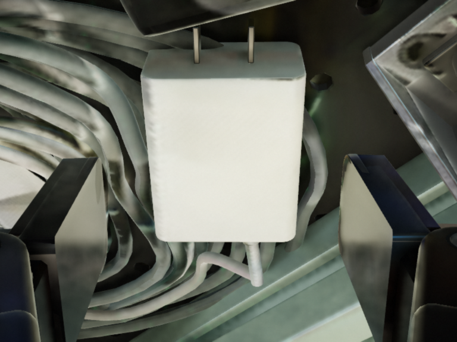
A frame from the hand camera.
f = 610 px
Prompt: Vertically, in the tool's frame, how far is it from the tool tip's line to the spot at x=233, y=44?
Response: up 24mm

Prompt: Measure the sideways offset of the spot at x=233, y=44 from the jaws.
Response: right 2mm

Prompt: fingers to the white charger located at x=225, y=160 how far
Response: 22mm

